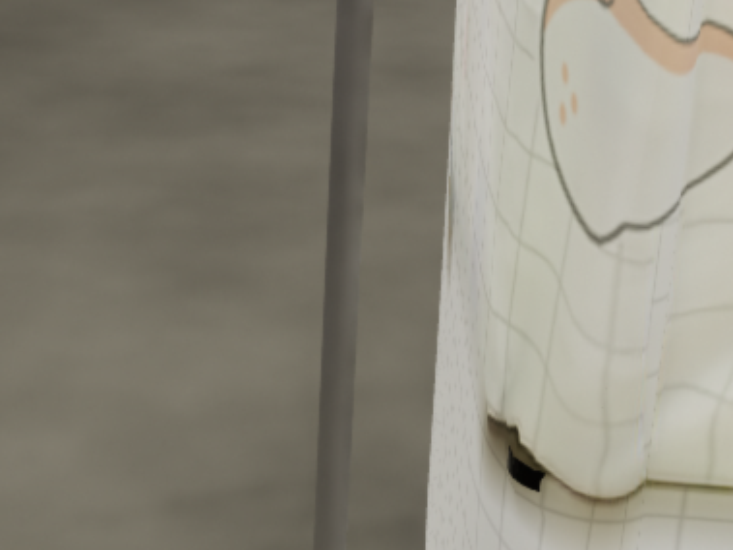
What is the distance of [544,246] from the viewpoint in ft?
5.36

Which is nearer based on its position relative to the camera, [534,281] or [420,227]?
[534,281]

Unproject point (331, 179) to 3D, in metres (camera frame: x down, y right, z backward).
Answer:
(-0.058, -0.021, -1.342)

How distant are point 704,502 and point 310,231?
2.26m

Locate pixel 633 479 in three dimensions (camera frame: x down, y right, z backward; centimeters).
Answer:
(15.1, 19.8, -163.5)

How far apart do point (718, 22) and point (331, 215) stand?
0.34 meters

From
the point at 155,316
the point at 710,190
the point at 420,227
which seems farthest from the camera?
the point at 420,227

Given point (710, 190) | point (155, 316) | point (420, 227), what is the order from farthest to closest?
point (420, 227)
point (155, 316)
point (710, 190)

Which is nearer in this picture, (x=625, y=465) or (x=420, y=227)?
(x=625, y=465)

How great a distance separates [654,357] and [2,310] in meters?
2.08

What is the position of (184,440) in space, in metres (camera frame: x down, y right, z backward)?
(0.237, -0.261, -3.170)

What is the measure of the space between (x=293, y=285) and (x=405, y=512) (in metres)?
0.73

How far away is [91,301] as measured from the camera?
357.0cm

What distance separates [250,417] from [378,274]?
55.2 centimetres

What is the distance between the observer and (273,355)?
11.240 feet

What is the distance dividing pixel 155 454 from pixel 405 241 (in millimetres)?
861

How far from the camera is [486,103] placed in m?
1.82

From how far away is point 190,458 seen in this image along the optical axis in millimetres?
3125

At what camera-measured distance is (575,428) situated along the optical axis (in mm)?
1624

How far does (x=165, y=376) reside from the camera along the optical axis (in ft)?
10.97

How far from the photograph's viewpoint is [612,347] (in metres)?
1.59

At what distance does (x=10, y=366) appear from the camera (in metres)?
3.35
